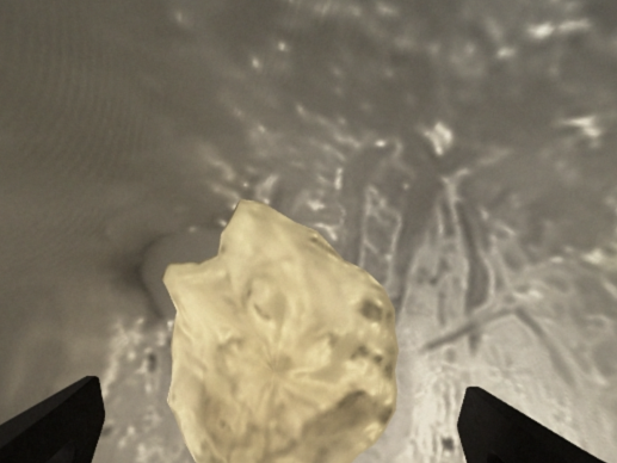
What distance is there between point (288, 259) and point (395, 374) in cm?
6.7

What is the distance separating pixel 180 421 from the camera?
0.484ft

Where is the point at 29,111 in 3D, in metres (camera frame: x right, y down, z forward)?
(-0.059, -0.025, 0.084)

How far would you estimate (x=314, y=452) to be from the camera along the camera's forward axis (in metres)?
0.132

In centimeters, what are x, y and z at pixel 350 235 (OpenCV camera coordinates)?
(1.6, 0.2, 16.0)

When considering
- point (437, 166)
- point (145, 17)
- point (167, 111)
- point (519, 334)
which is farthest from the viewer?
point (519, 334)

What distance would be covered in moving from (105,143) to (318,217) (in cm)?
7.9

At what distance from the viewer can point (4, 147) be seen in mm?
87

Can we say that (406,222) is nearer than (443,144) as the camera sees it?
No

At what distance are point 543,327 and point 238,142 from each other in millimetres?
117

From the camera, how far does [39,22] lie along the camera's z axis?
0.236ft

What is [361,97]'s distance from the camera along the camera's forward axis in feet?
0.357

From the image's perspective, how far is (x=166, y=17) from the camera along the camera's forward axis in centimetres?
8.1

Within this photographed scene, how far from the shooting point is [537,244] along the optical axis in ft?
0.424

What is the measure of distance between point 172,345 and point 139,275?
0.095ft

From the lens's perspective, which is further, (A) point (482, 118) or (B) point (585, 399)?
(B) point (585, 399)

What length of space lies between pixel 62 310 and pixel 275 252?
0.073 metres

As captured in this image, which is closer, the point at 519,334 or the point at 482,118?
the point at 482,118

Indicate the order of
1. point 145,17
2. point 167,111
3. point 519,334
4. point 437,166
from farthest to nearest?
point 519,334 > point 437,166 > point 167,111 > point 145,17

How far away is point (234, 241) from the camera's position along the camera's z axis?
0.451ft

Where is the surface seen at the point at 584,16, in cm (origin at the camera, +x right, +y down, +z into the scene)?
(4.9, -3.8, 7.8)

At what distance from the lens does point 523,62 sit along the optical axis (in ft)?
0.294

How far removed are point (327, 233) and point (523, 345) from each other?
7.9 cm
